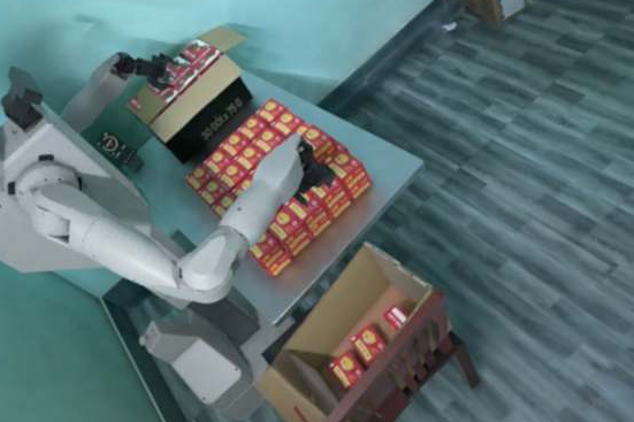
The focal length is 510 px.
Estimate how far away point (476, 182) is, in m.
2.51
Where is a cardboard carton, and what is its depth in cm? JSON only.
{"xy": [212, 87], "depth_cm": 203.6}
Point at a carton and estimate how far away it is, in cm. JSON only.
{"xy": [491, 1], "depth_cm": 279.7}
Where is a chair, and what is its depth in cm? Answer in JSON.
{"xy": [383, 403], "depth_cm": 155.3}
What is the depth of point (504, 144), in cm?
254.6
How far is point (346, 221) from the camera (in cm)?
171.6
